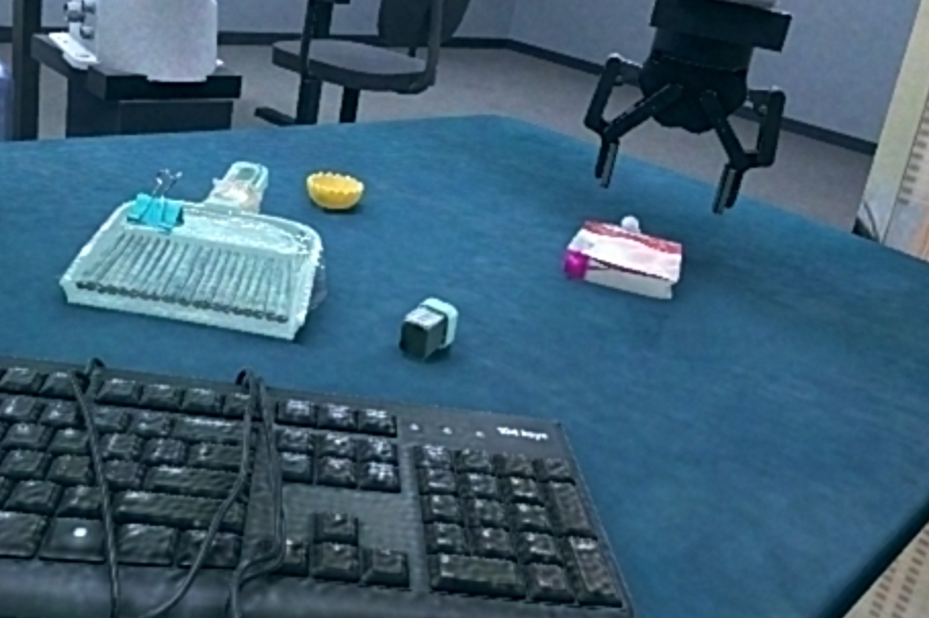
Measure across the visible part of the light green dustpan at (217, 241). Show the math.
True size: about 14.3 cm
Edge pixels: (104, 223), (325, 260)
Apparent size = sqrt((325 - 104)^2 + (260 - 223)^2) = 224 px
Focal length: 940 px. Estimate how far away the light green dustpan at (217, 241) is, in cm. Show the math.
Distance from the camera = focal length * true size / apparent size = 940 * 14.3 / 224 = 60.0 cm
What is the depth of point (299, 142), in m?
0.98
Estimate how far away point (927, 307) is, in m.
0.81
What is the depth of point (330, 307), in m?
0.61
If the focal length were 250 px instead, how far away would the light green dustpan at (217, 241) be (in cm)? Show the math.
Distance from the camera = focal length * true size / apparent size = 250 * 14.3 / 224 = 16.0 cm
